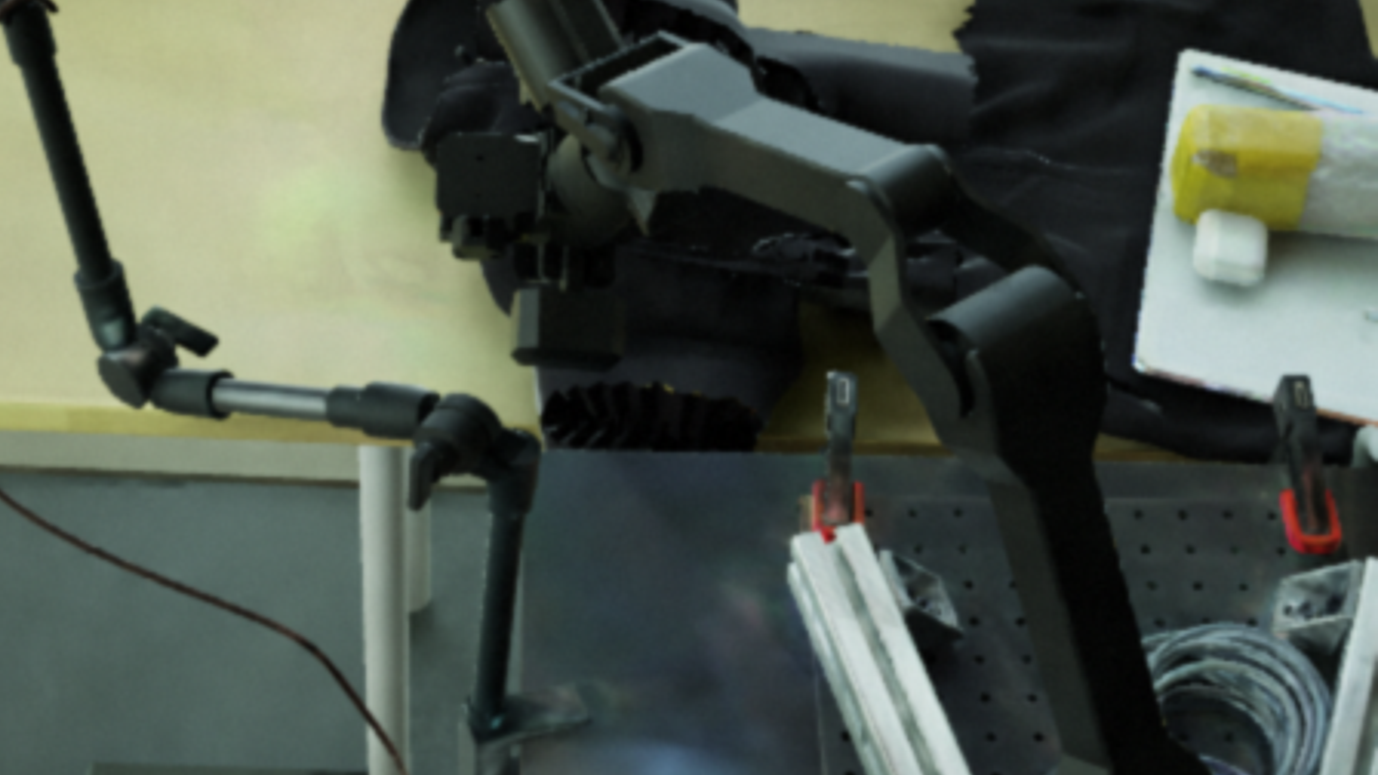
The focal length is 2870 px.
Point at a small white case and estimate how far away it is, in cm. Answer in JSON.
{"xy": [1231, 250], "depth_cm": 176.1}
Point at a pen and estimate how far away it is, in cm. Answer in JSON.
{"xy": [1250, 87], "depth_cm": 188.6}
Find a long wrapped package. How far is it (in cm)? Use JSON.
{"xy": [1336, 173], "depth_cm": 176.8}
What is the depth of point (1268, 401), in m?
1.716
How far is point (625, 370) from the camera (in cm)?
167.8
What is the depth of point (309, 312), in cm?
176.3
